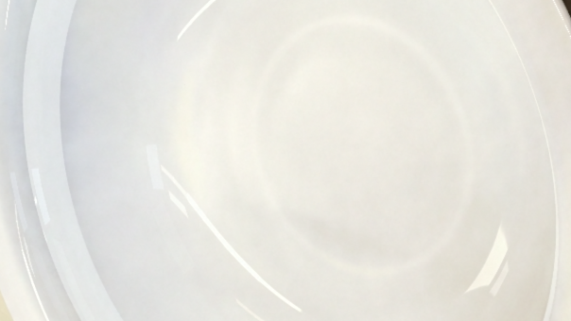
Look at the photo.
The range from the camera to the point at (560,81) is 0.173 metres.
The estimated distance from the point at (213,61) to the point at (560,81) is 0.157 metres.
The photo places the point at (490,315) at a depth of 0.261 metres.
